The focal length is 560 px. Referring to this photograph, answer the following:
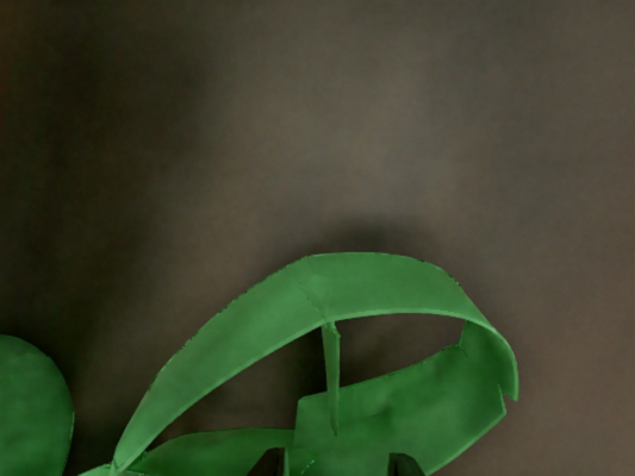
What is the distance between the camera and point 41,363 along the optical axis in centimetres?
13.7

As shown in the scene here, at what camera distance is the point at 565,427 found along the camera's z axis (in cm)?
11.7

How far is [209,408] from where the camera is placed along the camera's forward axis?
0.134m

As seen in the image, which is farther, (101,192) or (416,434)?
(101,192)

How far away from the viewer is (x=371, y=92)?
0.111 metres

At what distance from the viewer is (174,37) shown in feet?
0.383

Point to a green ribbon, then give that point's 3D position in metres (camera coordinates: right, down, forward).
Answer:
[436,419], at (0.022, 0.034, 0.104)

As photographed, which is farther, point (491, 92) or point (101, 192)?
point (101, 192)

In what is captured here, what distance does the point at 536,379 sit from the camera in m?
0.116

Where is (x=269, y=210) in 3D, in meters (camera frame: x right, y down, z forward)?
(-0.010, -0.006, 0.120)

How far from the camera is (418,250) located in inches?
4.56

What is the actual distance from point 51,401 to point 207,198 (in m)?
0.064

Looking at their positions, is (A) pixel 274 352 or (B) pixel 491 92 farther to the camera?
(A) pixel 274 352

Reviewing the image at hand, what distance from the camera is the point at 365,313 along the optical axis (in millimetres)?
79

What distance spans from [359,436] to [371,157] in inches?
2.20

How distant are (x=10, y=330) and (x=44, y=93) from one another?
60mm

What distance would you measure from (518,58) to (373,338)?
63 mm

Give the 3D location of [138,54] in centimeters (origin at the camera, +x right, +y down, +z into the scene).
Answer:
(-3.8, -3.9, 11.9)
